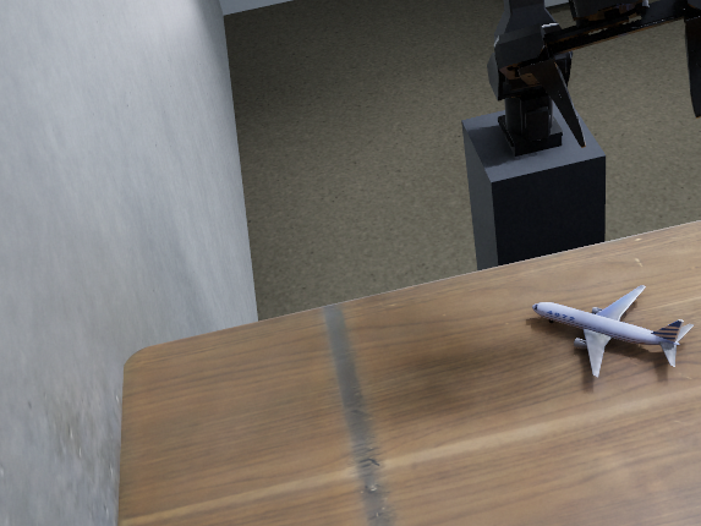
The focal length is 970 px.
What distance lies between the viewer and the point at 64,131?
3.273 ft

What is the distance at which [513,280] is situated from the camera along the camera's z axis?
1.00m

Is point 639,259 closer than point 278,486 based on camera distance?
No

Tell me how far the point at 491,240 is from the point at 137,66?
64.3cm

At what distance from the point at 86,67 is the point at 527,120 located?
1.726ft

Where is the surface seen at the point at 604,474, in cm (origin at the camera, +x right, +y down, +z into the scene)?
(21.4, 17.8, 80.9)

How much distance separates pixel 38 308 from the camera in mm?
789

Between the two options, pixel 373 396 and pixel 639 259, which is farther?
pixel 639 259

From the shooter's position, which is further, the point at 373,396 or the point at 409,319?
the point at 409,319

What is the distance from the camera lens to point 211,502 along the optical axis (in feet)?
2.81

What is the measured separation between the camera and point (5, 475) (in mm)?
646

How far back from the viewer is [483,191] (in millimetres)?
1197

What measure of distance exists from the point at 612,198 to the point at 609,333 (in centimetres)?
158.8

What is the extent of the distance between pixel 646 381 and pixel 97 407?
0.50 m

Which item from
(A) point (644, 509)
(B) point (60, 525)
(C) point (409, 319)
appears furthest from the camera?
(C) point (409, 319)

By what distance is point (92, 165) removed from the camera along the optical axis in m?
1.08

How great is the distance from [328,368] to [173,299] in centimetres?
45.5

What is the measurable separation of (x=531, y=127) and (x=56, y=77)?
531mm

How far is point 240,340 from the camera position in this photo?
3.290ft

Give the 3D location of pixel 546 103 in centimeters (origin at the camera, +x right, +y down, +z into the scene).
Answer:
(22.8, -18.6, 112.3)

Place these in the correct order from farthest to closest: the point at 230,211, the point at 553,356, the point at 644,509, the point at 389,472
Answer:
the point at 230,211, the point at 553,356, the point at 389,472, the point at 644,509

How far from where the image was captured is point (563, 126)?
119.3cm

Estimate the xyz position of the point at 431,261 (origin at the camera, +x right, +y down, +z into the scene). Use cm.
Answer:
(19.7, -0.4, 235.7)
